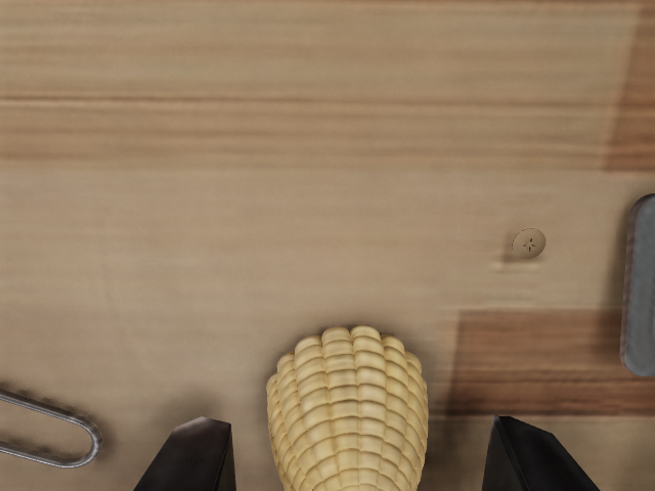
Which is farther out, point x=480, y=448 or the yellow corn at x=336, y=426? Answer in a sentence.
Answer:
Of point x=480, y=448 and the yellow corn at x=336, y=426, the more distant from the viewpoint is point x=480, y=448.
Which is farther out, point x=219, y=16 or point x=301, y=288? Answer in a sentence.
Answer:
Of point x=219, y=16 and point x=301, y=288, the more distant from the viewpoint is point x=301, y=288.
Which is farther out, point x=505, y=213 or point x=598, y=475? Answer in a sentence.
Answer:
Of point x=505, y=213 and point x=598, y=475, the more distant from the viewpoint is point x=598, y=475.
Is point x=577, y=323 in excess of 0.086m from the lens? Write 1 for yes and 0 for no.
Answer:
1
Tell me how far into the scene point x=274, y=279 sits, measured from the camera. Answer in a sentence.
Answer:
The distance between the lens and point x=274, y=279 is 0.113m.
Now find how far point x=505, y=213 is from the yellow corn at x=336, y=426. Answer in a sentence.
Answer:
The segment joining the yellow corn at x=336, y=426 and point x=505, y=213 has a length of 0.054m.
